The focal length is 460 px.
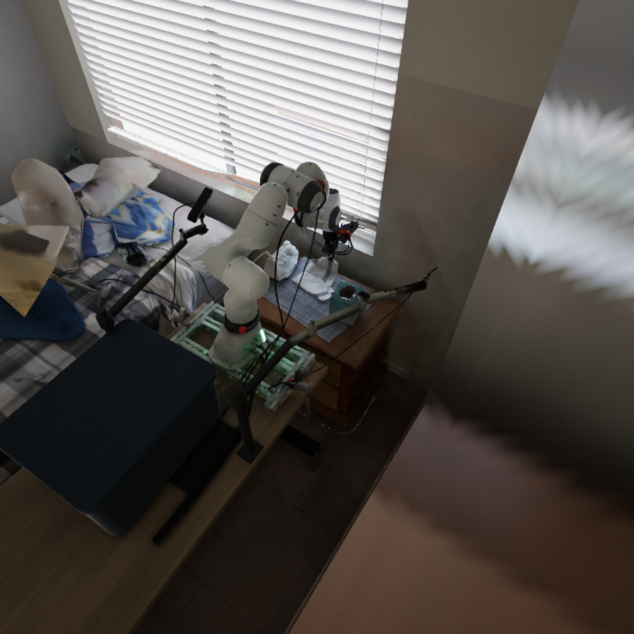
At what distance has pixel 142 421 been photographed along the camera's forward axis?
1239 mm

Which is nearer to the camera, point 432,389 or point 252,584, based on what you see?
point 252,584

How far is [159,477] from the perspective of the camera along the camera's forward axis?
1.33m

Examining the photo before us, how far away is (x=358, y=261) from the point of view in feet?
7.09

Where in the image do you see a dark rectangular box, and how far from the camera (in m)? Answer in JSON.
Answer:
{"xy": [138, 388], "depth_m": 1.307}

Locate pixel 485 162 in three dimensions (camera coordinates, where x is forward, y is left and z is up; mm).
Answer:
(1516, -561, 514)

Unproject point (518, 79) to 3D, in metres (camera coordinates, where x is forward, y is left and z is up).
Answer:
(1.312, -0.580, 0.682)

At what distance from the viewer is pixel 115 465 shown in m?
1.16

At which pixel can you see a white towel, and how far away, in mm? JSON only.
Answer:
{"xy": [320, 280], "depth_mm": 2129}

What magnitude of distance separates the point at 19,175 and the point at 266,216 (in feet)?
4.33

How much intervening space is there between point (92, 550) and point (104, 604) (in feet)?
0.48

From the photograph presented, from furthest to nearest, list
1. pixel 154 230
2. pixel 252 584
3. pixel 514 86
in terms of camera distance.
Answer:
pixel 154 230, pixel 252 584, pixel 514 86

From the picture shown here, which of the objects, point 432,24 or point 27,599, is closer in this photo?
point 27,599

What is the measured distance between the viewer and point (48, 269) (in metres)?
1.64

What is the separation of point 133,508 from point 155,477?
0.309ft

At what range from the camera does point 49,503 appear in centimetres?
134.6

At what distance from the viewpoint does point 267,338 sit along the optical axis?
173.1cm

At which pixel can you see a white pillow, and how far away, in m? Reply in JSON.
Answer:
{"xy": [99, 194], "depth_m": 2.152}

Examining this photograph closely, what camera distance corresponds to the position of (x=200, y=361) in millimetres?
1374

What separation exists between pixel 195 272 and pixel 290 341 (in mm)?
996
